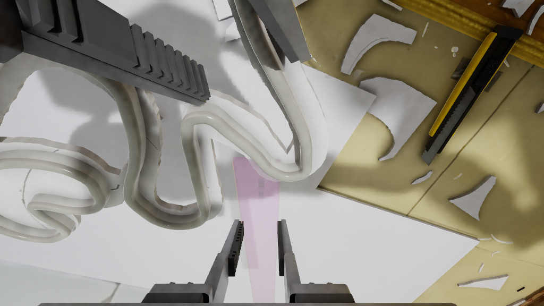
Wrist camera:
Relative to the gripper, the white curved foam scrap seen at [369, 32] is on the right.
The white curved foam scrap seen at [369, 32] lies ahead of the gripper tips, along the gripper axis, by ten centimetres.
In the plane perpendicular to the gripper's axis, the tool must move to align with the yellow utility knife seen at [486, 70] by twenty-four centimetres to the right and thirteen centimetres up.
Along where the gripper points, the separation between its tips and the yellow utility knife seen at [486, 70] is ten centimetres.
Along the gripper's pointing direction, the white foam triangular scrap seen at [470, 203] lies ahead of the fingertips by eighteen centimetres.
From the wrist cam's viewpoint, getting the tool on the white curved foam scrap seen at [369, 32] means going up.
